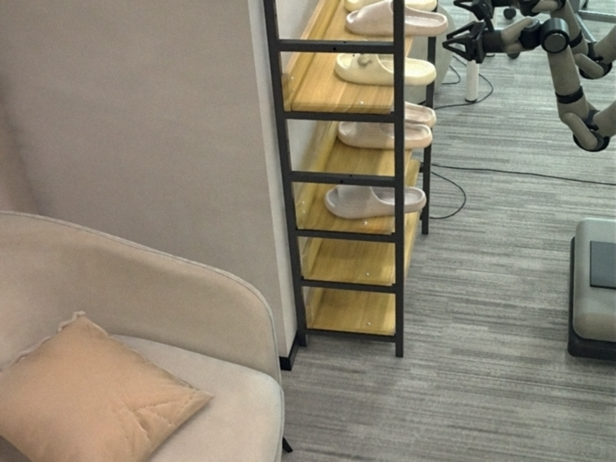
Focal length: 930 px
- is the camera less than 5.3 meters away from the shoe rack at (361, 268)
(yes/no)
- yes
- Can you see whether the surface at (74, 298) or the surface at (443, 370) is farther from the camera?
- The surface at (443, 370) lies farther out.
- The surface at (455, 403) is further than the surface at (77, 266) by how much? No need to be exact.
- 0.4 meters.
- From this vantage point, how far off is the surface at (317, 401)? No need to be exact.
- About 2.6 meters.
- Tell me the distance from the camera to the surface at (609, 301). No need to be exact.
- The surface at (609, 301) sits about 2.6 meters away.
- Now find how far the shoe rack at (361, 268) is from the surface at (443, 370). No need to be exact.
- Close to 0.4 meters.
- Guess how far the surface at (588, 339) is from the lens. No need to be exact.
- Close to 2.6 meters.
